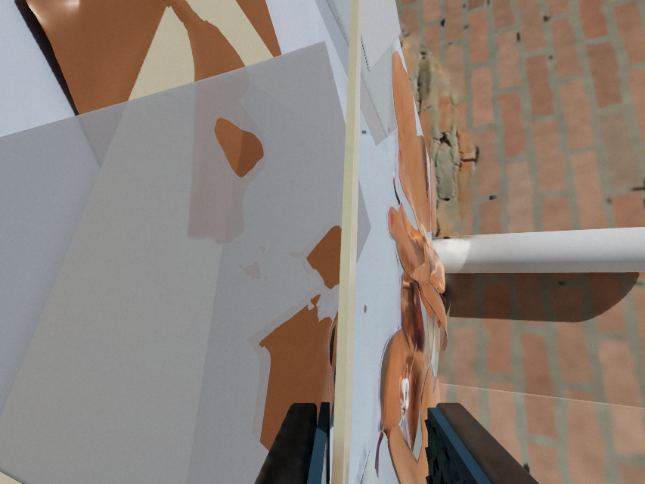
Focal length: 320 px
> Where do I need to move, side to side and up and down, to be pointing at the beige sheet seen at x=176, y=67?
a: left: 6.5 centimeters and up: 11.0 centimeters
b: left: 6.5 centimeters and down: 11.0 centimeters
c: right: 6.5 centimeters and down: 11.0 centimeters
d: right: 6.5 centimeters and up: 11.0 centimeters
a
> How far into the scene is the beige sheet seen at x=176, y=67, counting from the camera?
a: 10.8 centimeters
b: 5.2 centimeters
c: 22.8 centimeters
a
